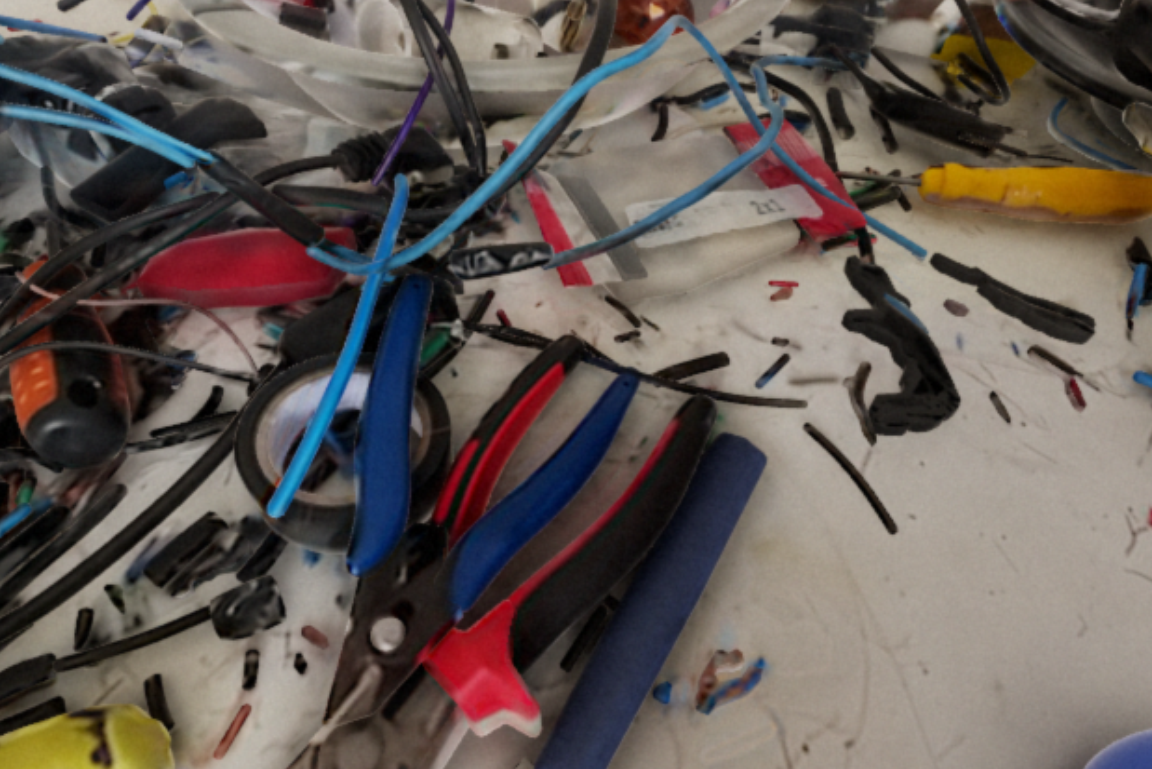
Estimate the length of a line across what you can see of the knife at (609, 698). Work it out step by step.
True span ≈ 1.5 cm
Edge pixels: (578, 679), (636, 715)
Span in the image = √((636 − 578)² + (715 − 679)²) = 68 px
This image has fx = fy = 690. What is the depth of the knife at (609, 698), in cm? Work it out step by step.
Depth = focal length × true span / span in the image = 690 × 1.5 / 68 = 15.2 cm
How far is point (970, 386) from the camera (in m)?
0.221
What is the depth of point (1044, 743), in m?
0.153
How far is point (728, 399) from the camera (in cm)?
20.7
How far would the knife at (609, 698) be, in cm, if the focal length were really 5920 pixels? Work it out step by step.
Depth = focal length × true span / span in the image = 5920 × 1.5 / 68 = 130.6 cm
